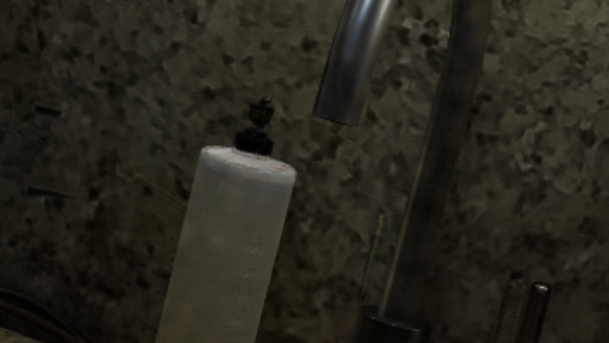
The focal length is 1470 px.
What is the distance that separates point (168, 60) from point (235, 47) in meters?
0.05

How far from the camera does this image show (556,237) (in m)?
0.91

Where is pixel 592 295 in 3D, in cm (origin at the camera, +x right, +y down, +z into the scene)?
(17.9, 7.7, 90.6)

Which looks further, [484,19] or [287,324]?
[287,324]

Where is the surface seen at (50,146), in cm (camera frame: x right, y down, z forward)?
(-17.7, -1.7, 102.8)

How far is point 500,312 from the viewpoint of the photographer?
92.6cm

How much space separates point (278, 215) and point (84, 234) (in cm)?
18.2

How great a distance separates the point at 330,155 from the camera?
960 millimetres

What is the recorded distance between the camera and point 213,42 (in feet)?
3.23

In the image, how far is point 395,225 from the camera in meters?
0.95

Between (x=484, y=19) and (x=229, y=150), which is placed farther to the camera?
(x=229, y=150)

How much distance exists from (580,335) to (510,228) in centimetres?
8.0

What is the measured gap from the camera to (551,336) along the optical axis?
91.6 cm

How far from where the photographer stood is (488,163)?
3.035 feet

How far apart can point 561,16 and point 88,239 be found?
14.16 inches

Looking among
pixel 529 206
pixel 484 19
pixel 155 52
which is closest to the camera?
pixel 484 19

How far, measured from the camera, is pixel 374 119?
949 mm

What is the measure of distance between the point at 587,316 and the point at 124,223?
1.057ft

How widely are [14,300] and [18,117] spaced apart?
0.13 meters

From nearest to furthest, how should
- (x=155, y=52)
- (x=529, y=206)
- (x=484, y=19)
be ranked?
(x=484, y=19)
(x=529, y=206)
(x=155, y=52)

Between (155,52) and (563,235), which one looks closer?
(563,235)

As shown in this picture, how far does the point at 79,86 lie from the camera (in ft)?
3.34

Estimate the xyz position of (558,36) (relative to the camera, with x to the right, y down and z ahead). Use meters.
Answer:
(0.157, -0.084, 0.907)
